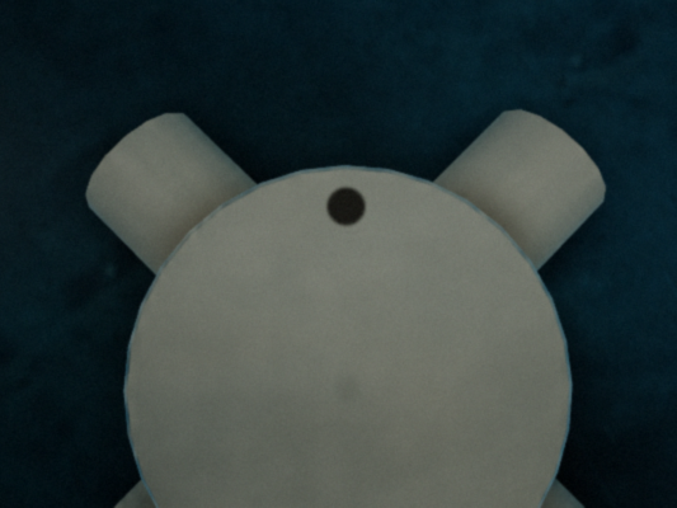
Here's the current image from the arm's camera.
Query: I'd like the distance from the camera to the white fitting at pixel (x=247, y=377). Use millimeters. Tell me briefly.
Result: Roughly 86 millimeters from the viewpoint.
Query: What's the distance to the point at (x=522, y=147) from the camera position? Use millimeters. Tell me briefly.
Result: About 98 millimeters.
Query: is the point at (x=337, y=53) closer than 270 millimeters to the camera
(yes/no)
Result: yes
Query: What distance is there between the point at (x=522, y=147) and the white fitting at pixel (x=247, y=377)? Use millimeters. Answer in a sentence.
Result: It's about 59 millimeters.
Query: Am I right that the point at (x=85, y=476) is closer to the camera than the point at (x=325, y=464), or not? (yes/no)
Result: no
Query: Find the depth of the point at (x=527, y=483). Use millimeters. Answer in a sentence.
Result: I'd estimate 85 millimeters.
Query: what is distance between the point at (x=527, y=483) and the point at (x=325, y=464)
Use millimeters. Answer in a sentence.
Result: That's roughly 30 millimeters.
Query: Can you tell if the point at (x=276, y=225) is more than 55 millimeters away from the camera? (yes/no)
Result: yes
